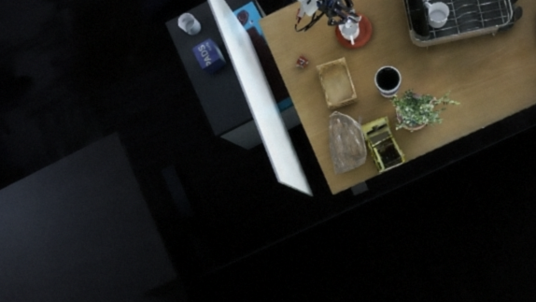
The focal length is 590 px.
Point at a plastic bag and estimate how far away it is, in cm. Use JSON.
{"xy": [352, 152], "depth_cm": 207.6}
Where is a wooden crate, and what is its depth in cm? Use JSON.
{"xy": [329, 72], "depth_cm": 221.1}
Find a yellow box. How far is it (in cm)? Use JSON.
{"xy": [381, 130], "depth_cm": 208.1}
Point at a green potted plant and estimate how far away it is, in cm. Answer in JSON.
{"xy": [412, 113], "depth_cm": 198.5}
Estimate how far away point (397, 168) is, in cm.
290.7
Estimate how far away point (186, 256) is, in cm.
297.8
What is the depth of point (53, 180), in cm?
233.2
